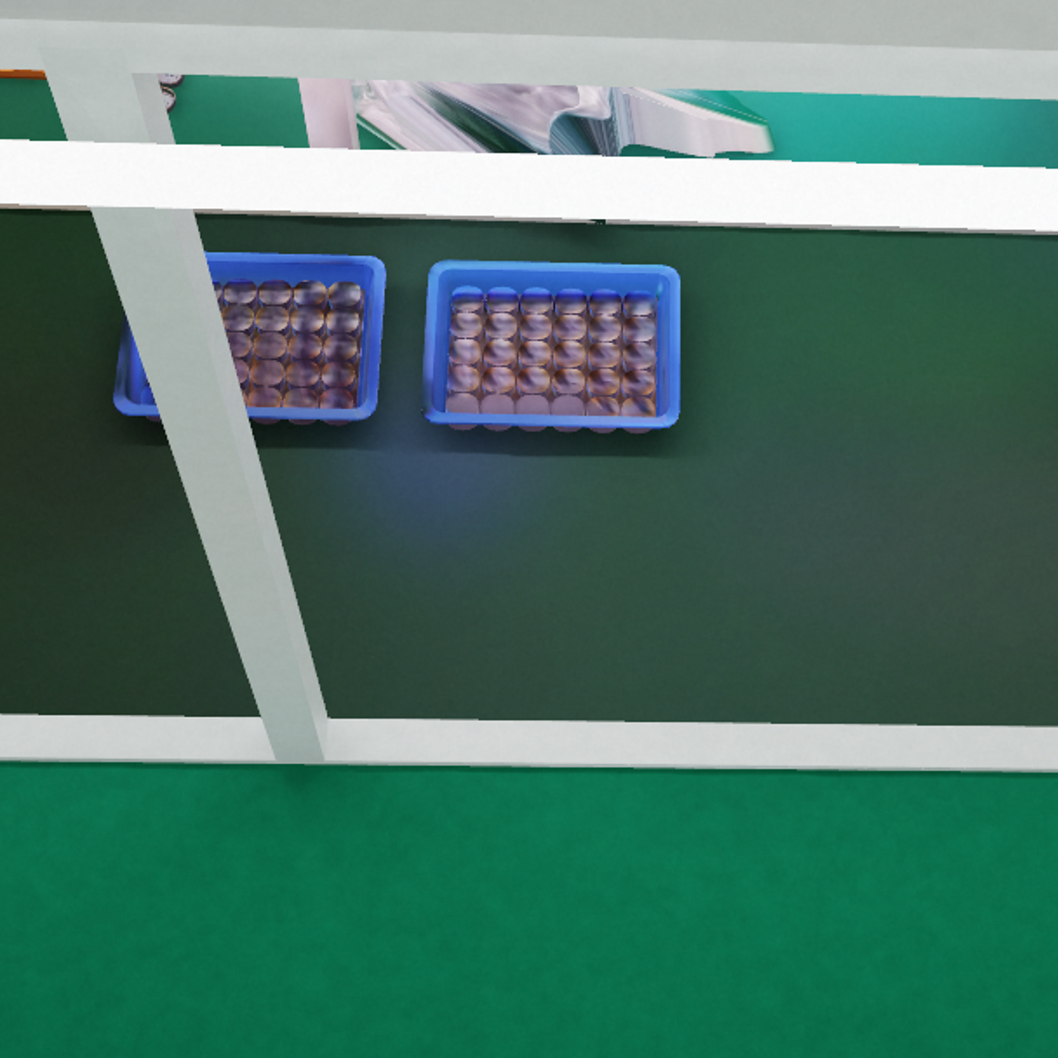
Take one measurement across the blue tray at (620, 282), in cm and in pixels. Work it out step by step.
True size ~ 22.8 cm
Opposite edges: (424, 341), (680, 347)
Size in pixels = sqrt((680 - 424)**2 + (347 - 341)**2) = 256 px
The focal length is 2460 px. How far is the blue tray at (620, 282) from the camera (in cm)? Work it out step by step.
Depth = focal length * true size / size in pixels = 2460 * 22.8 / 256 = 219.1 cm
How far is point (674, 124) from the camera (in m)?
2.259
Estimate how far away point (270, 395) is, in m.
2.171
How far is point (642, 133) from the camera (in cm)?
228.4
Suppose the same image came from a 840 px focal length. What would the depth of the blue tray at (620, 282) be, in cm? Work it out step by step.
Depth = focal length * true size / size in pixels = 840 * 22.8 / 256 = 74.8 cm
